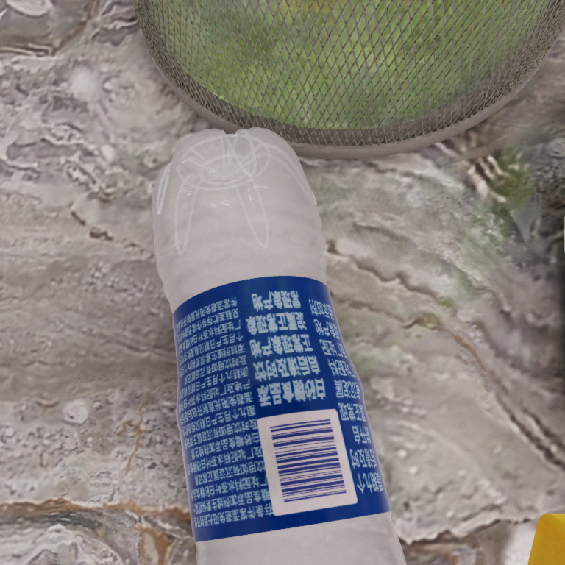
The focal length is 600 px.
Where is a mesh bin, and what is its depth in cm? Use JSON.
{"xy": [402, 137], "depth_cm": 27.6}
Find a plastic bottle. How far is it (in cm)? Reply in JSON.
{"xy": [228, 255], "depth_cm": 20.1}
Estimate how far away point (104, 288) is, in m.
0.27
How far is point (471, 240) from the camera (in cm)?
25.8
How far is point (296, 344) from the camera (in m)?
0.19
